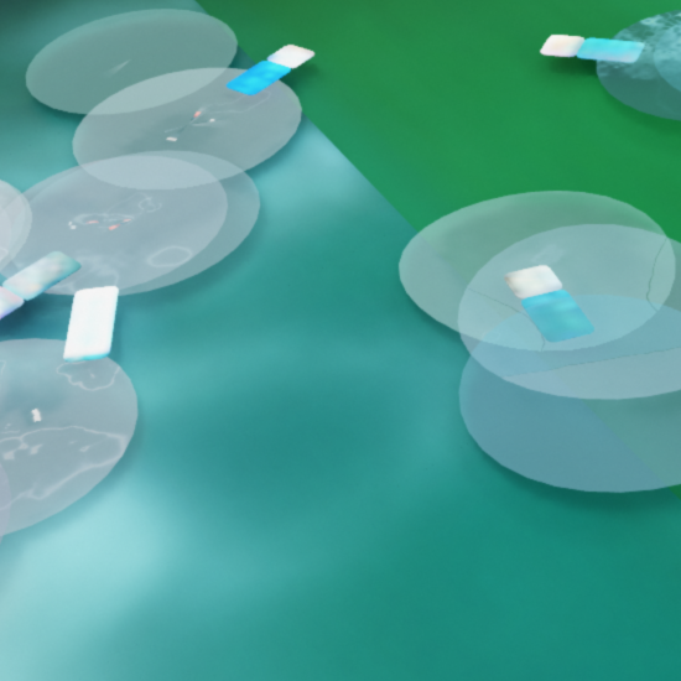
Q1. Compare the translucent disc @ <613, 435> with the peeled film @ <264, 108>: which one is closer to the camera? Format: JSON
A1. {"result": "translucent disc"}

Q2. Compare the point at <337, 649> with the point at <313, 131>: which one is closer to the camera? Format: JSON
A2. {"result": "point at <337, 649>"}

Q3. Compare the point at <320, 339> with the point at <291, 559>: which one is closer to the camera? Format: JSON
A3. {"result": "point at <291, 559>"}

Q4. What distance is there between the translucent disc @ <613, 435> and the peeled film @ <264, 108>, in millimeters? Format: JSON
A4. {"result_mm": 112}

